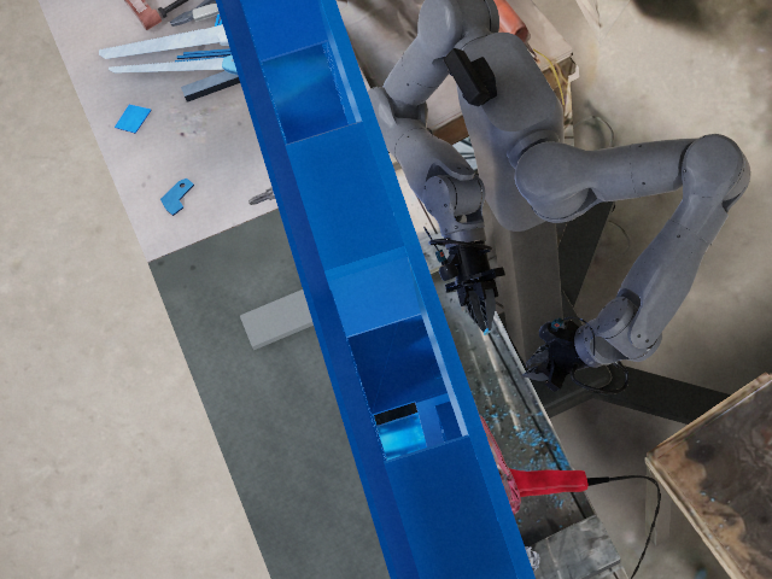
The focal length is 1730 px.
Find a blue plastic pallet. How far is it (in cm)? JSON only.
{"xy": [317, 130], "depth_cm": 280.4}
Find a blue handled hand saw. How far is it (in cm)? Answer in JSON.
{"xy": [168, 66], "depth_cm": 372.7}
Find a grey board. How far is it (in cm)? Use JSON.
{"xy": [270, 319], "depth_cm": 343.7}
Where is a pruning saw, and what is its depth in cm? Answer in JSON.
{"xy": [158, 45], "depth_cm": 378.5}
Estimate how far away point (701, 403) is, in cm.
398.1
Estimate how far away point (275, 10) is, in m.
2.453
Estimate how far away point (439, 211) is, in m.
3.148
